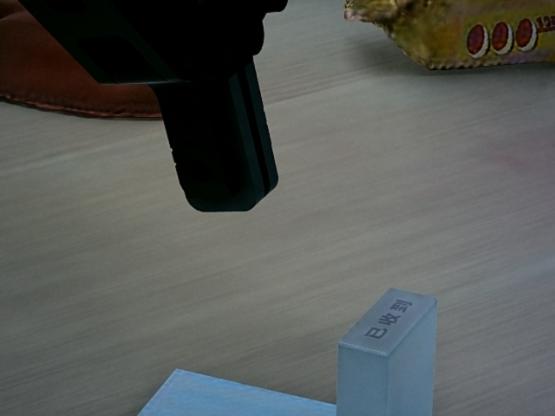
Q1. Work out how far the point at (x=202, y=55) is from the camera's viewpoint. Measure in m. Reply in plain English.
A1. The estimated depth of the point at (x=202, y=55) from the camera is 0.433 m.

Q2. how much farther is the point at (x=106, y=93) compared to the point at (x=153, y=32)
Measure in m. Reply in plain English.
A2. With the point at (x=153, y=32) set to zero depth, the point at (x=106, y=93) sits at 0.351 m.

Q3. distance camera the point at (x=311, y=411)
Measure in m. Reply in plain English.
A3. The depth at the point at (x=311, y=411) is 0.530 m.

Q4. What's the distance to the point at (x=443, y=55) from the camera position (m)? Reply in plain English.
A4. In this image, the depth of the point at (x=443, y=55) is roughly 0.800 m.

Q5. From where the camera sits, does the point at (x=255, y=81) lie nearer than the point at (x=460, y=26)?
A5. yes

